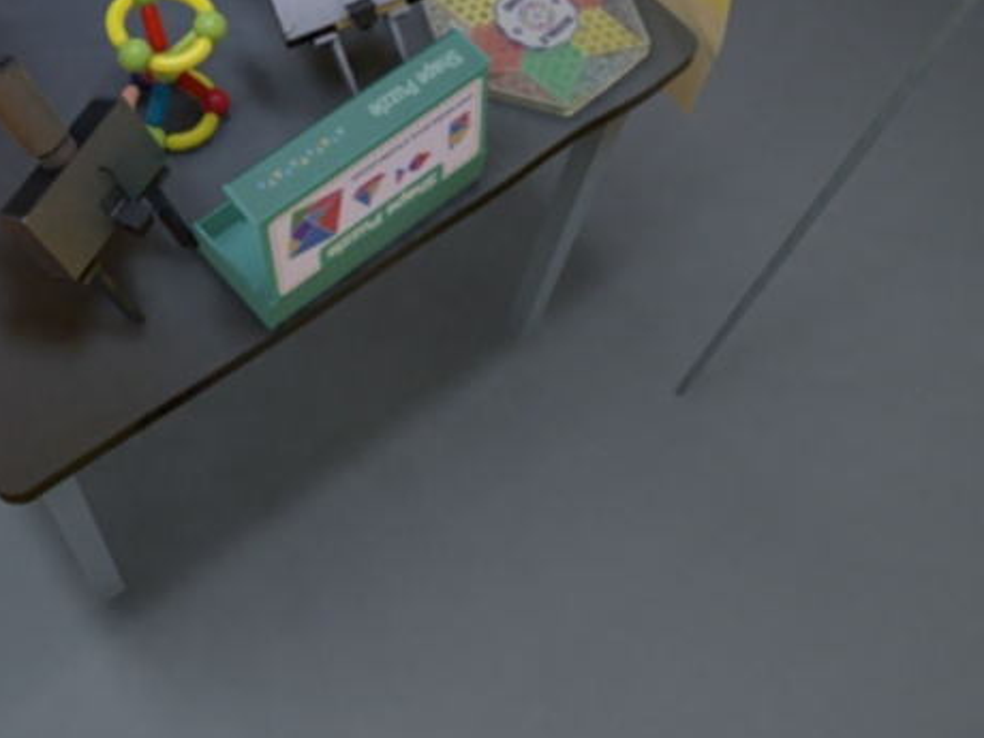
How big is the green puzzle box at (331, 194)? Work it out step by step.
Actual size ≈ 33.9 cm
Edge pixels: (221, 275), (487, 80)
Apparent size = √((487 - 221)² + (275 - 80)²) = 330 px
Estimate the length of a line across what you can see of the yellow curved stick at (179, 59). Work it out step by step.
Actual size ≈ 6.4 cm
Edge pixels: (154, 70), (211, 46)
Apparent size = √((211 - 154)² + (70 - 46)²) = 62 px
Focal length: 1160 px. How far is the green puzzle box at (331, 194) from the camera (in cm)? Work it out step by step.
Distance = focal length × actual size / apparent size = 1160 × 33.9 / 330 = 119.2 cm
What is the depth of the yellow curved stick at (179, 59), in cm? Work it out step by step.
Distance = focal length × actual size / apparent size = 1160 × 6.4 / 62 = 119.7 cm
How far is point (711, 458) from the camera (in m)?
1.989
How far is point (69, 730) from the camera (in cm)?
171.6
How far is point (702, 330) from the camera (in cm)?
210.5
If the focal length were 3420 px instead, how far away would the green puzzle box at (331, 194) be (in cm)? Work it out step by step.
Distance = focal length × actual size / apparent size = 3420 × 33.9 / 330 = 351.3 cm
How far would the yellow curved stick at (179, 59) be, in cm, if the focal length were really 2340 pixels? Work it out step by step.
Distance = focal length × actual size / apparent size = 2340 × 6.4 / 62 = 241.5 cm
